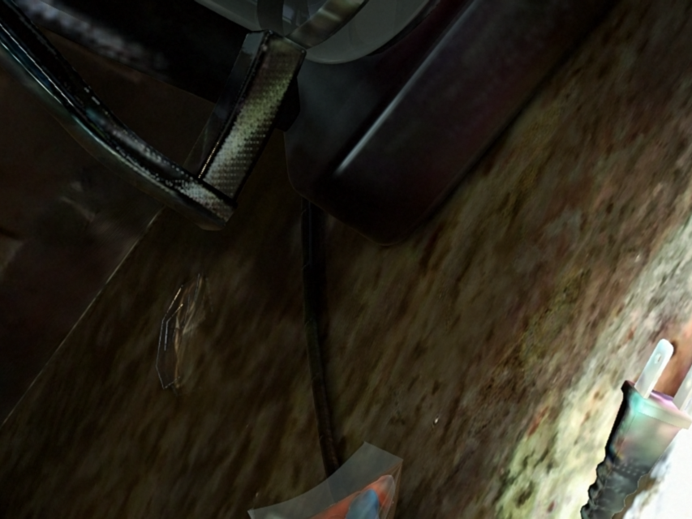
1. How far off is the power cable at [634, 449] from whoever took this picture? In cm, please.
64.0
2. I'd like the distance from the camera to the spot at pixel [22, 254]. In cm, please.
112.6
3. Depth estimate for the coffee equipment at [221, 177], please. In cm, please.
82.6
